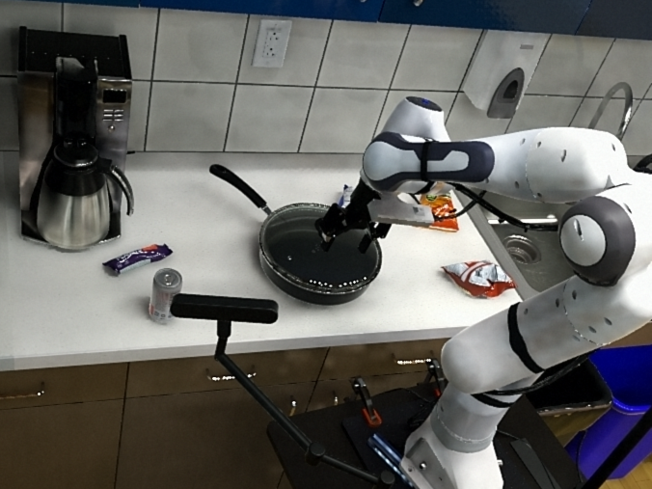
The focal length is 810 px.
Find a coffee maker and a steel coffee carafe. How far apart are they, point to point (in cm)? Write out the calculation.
Coffee maker: at (64, 83), depth ≈ 152.2 cm
Steel coffee carafe: at (78, 224), depth ≈ 166.0 cm
Difference across the image ≈ 25.5 cm
Depth difference = 166.0 − 152.2 = 13.8 cm
Straight-line distance = √(difference across the image² + depth difference²) = √(25.5² + 13.8²) = 29.0 cm
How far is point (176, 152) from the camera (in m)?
2.035
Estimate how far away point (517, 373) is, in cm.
126.9
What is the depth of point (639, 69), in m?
2.245
